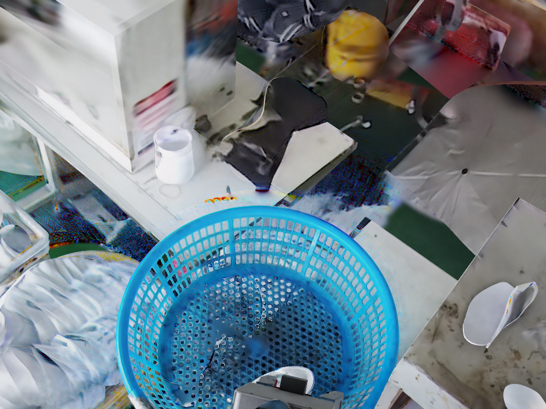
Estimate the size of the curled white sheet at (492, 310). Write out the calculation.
Real size ≈ 11.1 cm
Edge pixels: (464, 338), (519, 285)
Apparent size = √((519 − 464)² + (338 − 285)²) = 76 px
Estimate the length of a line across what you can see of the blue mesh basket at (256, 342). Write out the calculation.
Real size ≈ 53.2 cm
Edge pixels: (119, 307), (395, 307)
Apparent size = 395 − 119 = 276 px
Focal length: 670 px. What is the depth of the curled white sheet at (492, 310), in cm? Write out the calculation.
Distance = focal length × real size / apparent size = 670 × 11.1 / 76 = 97.9 cm
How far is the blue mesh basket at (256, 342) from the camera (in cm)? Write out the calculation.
Distance = focal length × real size / apparent size = 670 × 53.2 / 276 = 129.1 cm
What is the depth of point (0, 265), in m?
1.950
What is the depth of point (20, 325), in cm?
168.7
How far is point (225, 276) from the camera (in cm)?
146.8
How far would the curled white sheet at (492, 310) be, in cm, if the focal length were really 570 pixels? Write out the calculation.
Distance = focal length × real size / apparent size = 570 × 11.1 / 76 = 83.2 cm
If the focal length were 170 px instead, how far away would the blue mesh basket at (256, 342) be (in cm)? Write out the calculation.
Distance = focal length × real size / apparent size = 170 × 53.2 / 276 = 32.8 cm
